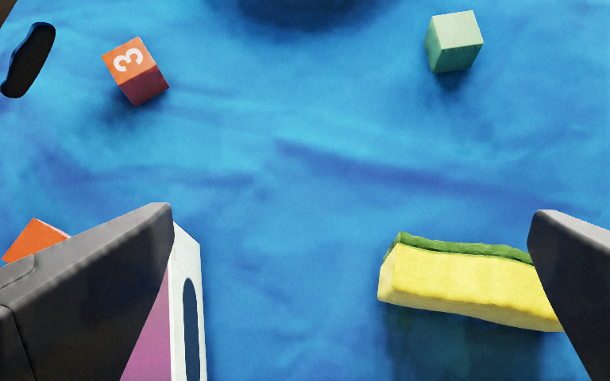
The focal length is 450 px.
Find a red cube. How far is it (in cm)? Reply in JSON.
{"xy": [126, 72], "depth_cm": 31.0}
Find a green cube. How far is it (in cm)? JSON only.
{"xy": [446, 36], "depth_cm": 31.3}
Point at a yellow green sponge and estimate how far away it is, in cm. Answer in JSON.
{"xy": [484, 285], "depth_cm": 21.3}
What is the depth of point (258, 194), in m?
0.310
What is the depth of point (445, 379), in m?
0.268
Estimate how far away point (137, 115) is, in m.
0.334
